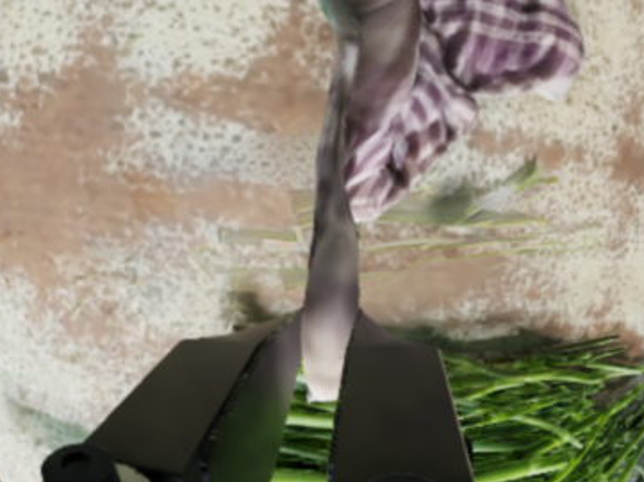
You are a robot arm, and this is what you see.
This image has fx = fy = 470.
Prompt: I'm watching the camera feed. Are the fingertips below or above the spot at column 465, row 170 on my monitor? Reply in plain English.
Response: In the frame, the fingertips are below the spot at column 465, row 170.

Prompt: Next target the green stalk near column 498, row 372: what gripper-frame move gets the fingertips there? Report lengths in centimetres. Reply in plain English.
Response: Estimate: 8 centimeters right, 10 centimeters down and 15 centimeters forward.

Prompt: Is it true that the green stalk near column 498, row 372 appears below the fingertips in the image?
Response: Yes.

